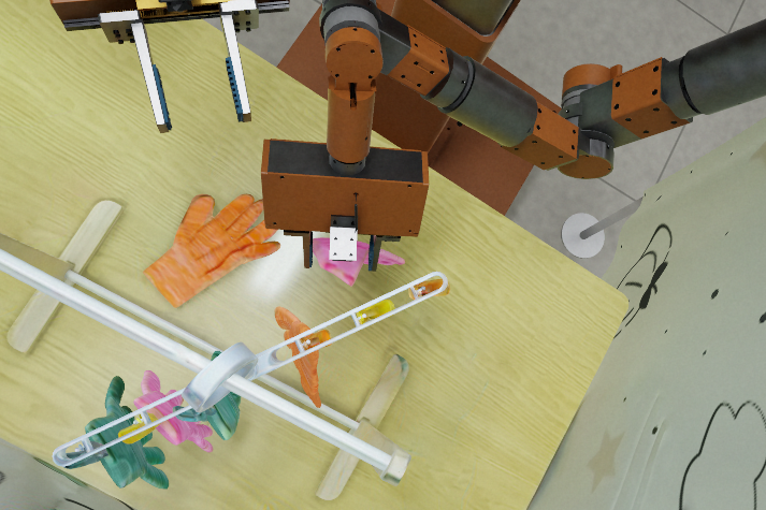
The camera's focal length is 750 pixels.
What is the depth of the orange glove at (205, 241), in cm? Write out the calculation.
True size: about 9.9 cm
Endpoints: (187, 209), (224, 274)
Size in the image = sqrt((224 - 187)^2 + (274 - 209)^2) = 75 px
Depth = focal length * true size / size in the image = 750 * 9.9 / 75 = 99.0 cm
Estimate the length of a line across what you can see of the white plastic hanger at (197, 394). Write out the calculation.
True size: about 35.8 cm
Endpoints: (62, 466), (421, 277)
Size in the image = sqrt((421 - 62)^2 + (466 - 277)^2) = 406 px
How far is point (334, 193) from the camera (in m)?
0.733
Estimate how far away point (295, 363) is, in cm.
83.0
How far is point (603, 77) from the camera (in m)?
0.831
